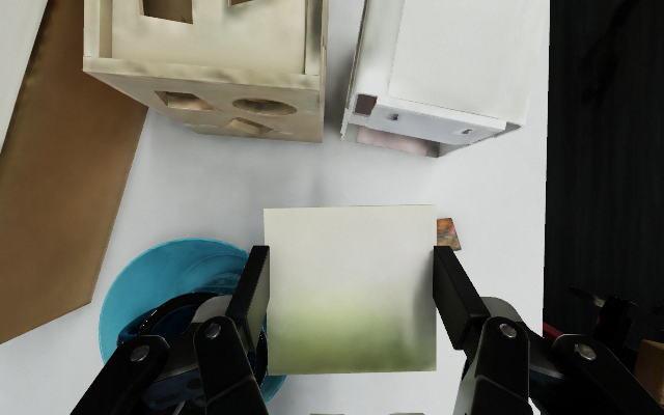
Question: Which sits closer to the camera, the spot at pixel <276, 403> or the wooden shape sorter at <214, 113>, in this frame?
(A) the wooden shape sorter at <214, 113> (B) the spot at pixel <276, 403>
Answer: A

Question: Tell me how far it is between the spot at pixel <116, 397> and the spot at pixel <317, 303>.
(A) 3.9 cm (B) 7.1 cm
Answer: B

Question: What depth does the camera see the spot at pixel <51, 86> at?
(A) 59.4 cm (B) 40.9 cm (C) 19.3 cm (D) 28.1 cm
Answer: C

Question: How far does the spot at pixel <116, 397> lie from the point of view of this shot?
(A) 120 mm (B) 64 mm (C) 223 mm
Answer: B

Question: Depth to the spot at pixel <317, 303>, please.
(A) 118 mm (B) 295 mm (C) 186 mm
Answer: A

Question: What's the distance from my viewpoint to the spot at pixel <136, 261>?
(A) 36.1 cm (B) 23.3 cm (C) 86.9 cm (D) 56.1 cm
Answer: B

